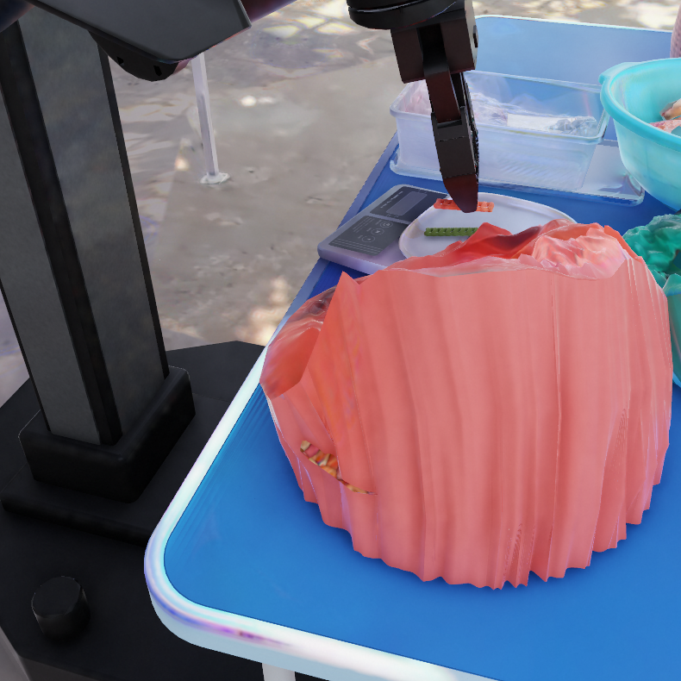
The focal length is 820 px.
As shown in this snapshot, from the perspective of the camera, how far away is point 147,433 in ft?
3.364

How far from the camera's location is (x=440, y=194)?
33.74 inches

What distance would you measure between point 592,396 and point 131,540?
2.341ft

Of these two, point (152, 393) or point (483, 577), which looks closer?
point (483, 577)

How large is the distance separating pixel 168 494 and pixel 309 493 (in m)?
0.528

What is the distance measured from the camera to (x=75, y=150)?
0.812m

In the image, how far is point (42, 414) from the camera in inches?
39.43

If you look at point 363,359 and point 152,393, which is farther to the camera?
point 152,393

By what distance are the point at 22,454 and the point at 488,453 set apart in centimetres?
86.3

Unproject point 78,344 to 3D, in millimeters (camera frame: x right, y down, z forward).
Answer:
(-284, 4, 902)

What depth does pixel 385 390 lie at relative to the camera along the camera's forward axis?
465 mm

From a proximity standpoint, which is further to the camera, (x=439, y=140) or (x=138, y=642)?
(x=138, y=642)

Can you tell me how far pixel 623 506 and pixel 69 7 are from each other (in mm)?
418

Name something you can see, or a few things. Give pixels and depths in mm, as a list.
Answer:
- red plastic bag [514,352]: 429 mm

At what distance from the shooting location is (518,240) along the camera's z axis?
2.228ft

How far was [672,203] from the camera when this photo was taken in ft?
2.694

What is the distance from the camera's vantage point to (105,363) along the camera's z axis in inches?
36.94

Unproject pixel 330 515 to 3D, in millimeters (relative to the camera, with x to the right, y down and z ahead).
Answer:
(-6, 115, 537)
